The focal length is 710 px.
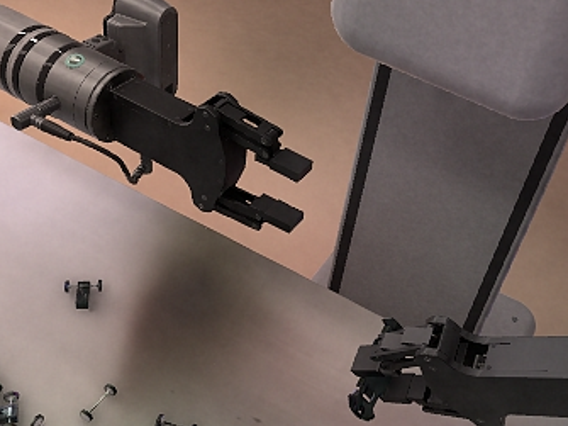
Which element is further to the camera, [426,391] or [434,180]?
[434,180]

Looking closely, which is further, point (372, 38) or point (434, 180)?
point (434, 180)

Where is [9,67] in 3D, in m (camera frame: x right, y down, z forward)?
(-0.188, -0.101, 0.523)

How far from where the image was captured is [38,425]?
0.54m

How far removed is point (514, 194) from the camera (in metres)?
0.77

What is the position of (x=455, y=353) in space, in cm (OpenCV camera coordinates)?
(9.2, 7.6, 37.5)

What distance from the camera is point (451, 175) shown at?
79.8cm

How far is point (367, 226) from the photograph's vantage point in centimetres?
91.4

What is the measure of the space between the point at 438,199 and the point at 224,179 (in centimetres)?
40.8

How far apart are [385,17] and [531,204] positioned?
336 mm

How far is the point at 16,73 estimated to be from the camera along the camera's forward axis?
521mm

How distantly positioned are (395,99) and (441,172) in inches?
3.95

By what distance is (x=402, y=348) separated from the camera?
389 mm

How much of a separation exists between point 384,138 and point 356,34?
281 millimetres

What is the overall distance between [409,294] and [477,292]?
0.10m

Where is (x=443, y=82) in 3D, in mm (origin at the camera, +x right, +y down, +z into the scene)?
(123, -101, 537)

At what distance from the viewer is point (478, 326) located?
0.91m

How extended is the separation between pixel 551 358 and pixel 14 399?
39.4 cm

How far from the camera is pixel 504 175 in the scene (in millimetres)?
760

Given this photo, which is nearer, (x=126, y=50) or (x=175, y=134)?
(x=175, y=134)

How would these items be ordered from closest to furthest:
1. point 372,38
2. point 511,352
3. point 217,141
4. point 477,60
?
point 511,352
point 217,141
point 477,60
point 372,38

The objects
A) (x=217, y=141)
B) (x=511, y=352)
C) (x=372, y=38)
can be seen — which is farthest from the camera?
(x=372, y=38)

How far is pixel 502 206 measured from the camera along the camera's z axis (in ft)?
2.57
